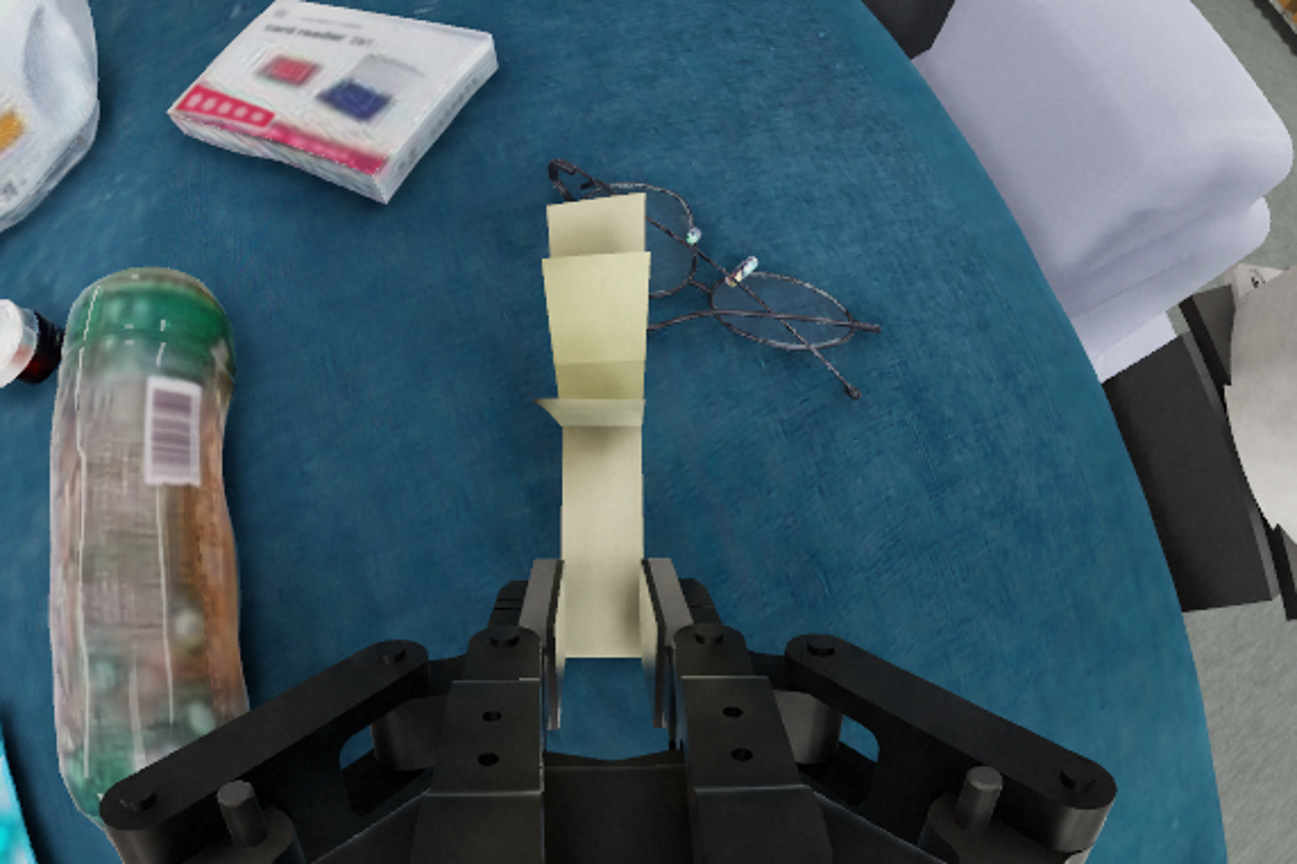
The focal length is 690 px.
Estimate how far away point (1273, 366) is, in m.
0.209
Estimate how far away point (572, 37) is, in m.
0.274
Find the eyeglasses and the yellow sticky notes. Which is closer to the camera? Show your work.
Eyeglasses: pixel (801, 305), depth ≈ 23.8 cm
Yellow sticky notes: pixel (615, 293), depth ≈ 12.2 cm
Depths: 12.2 < 23.8
Closer: yellow sticky notes
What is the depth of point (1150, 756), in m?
0.206
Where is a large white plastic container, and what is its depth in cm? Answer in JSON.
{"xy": [35, 107], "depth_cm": 20.3}
